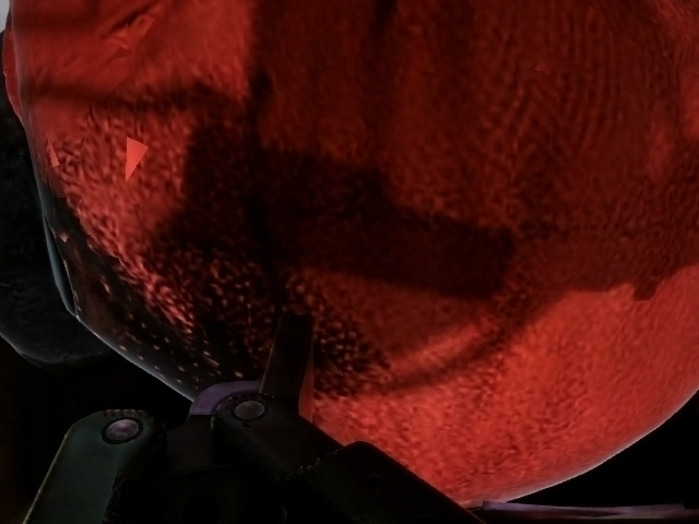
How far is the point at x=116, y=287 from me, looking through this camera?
About 22.6 cm from the camera.

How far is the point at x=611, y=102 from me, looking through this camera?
About 17.9 cm from the camera.

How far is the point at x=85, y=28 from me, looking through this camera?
About 21.4 cm from the camera.

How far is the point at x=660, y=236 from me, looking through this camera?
About 19.2 cm from the camera.

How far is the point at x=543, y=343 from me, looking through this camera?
About 20.1 cm from the camera.

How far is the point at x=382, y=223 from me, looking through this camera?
About 18.9 cm from the camera.

